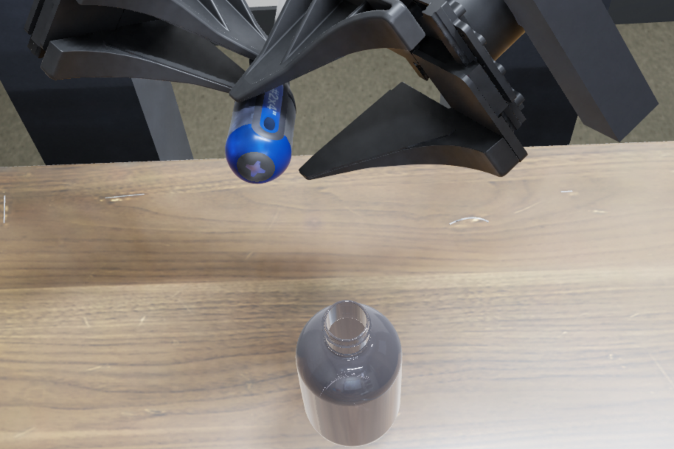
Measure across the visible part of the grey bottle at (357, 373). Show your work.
Physical size: about 6.0 cm
Edges: (298, 373), (401, 373)
Size in the image = 401 - 298 = 103 px
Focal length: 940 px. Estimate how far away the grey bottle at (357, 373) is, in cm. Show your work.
Distance = focal length * physical size / size in the image = 940 * 6.0 / 103 = 54.8 cm
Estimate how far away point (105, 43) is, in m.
0.511
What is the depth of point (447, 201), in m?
0.712
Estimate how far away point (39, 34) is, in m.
0.494
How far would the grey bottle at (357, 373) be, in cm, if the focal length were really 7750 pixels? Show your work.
Distance = focal length * physical size / size in the image = 7750 * 6.0 / 103 = 451.5 cm
